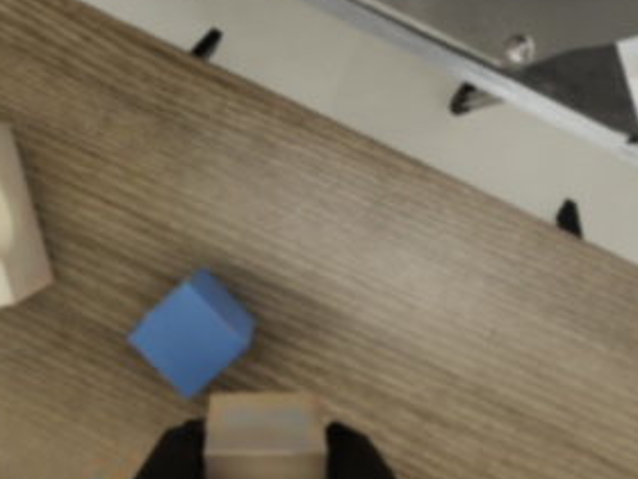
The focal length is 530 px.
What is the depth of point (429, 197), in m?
0.19
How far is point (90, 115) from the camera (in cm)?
19.1
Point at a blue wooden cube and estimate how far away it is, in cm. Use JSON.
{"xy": [176, 329], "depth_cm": 17.4}
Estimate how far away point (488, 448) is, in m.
0.21
